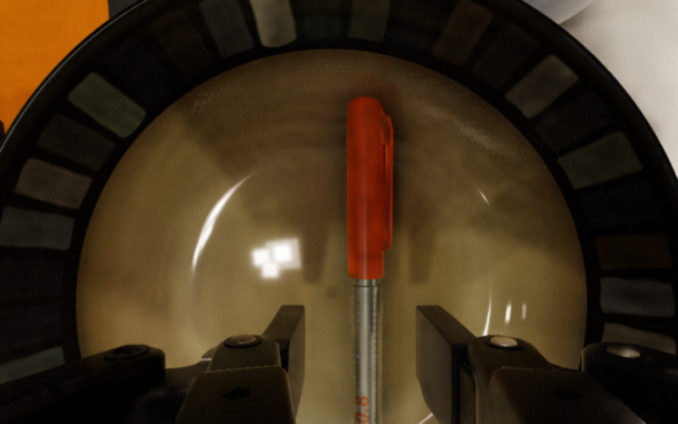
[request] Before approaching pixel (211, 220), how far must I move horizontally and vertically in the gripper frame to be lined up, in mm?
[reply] Move the gripper 55 mm to the left and 36 mm up.
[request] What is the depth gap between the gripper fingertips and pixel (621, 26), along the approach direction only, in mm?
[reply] Pixel (621, 26) is 48 mm ahead.
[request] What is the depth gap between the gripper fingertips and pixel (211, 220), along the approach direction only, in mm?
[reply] Pixel (211, 220) is 30 mm ahead.
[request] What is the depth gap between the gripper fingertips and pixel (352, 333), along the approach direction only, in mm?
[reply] Pixel (352, 333) is 16 mm ahead.
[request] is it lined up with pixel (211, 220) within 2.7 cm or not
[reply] No
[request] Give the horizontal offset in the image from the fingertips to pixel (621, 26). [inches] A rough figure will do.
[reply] 5 in to the right, approximately.
